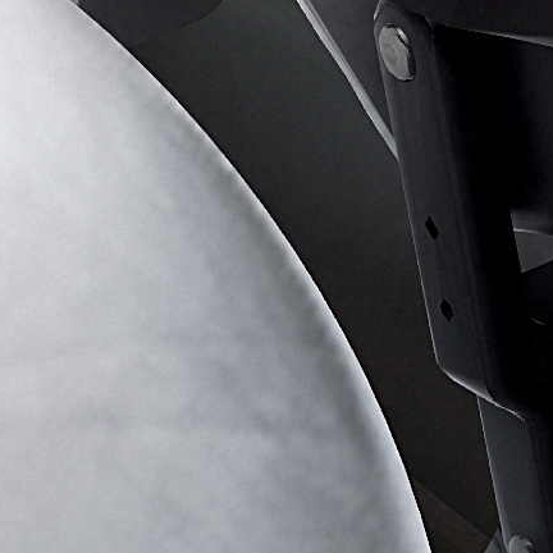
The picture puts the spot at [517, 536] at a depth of 35.9 centimetres.
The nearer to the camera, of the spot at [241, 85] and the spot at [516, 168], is the spot at [516, 168].
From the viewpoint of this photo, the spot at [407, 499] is 36.8 centimetres away.
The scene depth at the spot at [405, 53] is 33.1 centimetres.
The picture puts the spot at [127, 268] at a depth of 33.5 centimetres.
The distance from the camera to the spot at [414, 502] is 37.3 centimetres.
